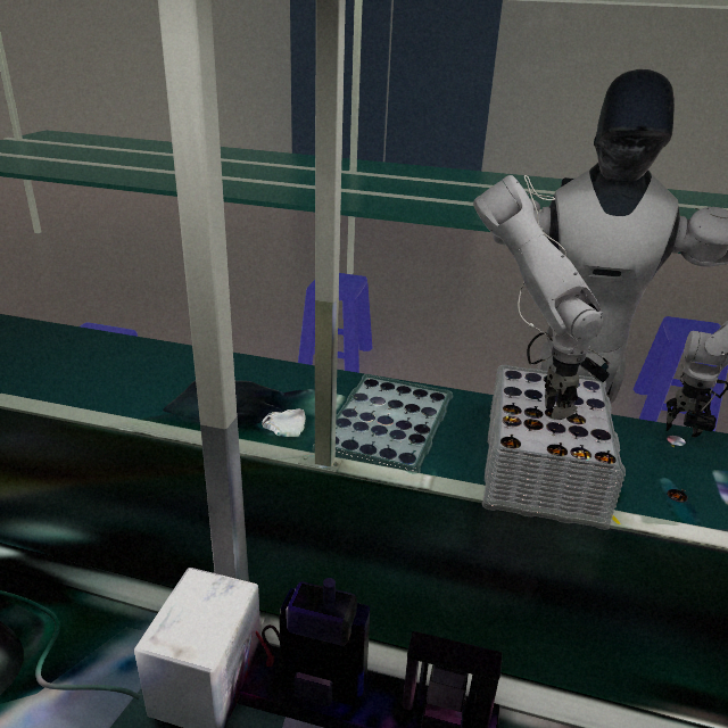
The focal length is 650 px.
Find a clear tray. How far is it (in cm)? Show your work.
Location: (435, 420)
Opposite edges: (339, 411), (435, 433)
Size in pixels = √((435 − 339)² + (433 − 411)²) = 98 px
Physical size ≈ 27.4 cm
Distance from the camera = focal length × physical size ÷ size in pixels = 650 × 27.4 ÷ 98 = 181.7 cm
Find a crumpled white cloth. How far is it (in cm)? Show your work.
Location: (287, 420)
Opposite edges: (263, 422), (304, 422)
Size in pixels = 304 − 263 = 41 px
Physical size ≈ 11.2 cm
Distance from the camera = focal length × physical size ÷ size in pixels = 650 × 11.2 ÷ 41 = 177.6 cm
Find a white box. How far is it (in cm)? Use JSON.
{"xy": [204, 656], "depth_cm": 93.2}
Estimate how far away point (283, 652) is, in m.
1.003
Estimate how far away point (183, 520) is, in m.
1.423
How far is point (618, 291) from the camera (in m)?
1.703
